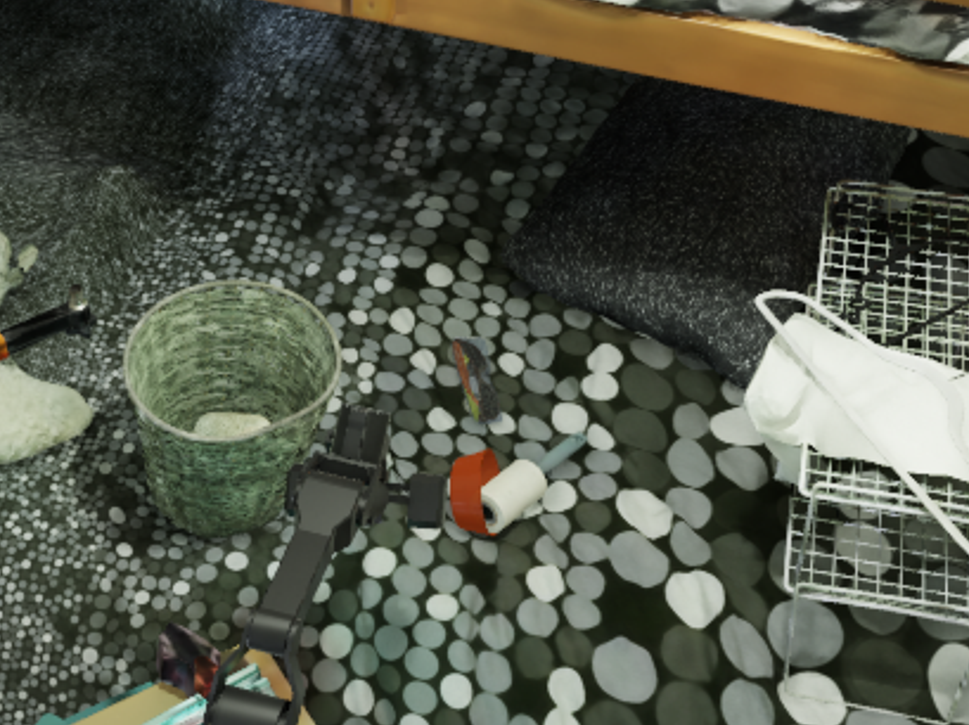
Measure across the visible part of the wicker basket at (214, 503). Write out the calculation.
Actual span ~ 33.5 cm
Edges: (213, 282), (268, 523)
Span in the image = sqrt((268 - 213)**2 + (523 - 282)**2) = 247 px
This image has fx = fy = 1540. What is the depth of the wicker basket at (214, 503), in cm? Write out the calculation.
Distance from the camera = focal length * actual span / span in the image = 1540 * 33.5 / 247 = 208.9 cm
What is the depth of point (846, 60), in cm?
176.2
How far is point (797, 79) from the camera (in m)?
1.795
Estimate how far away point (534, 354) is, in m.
2.376
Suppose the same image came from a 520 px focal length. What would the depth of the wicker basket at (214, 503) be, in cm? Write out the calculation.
Distance from the camera = focal length * actual span / span in the image = 520 * 33.5 / 247 = 70.5 cm
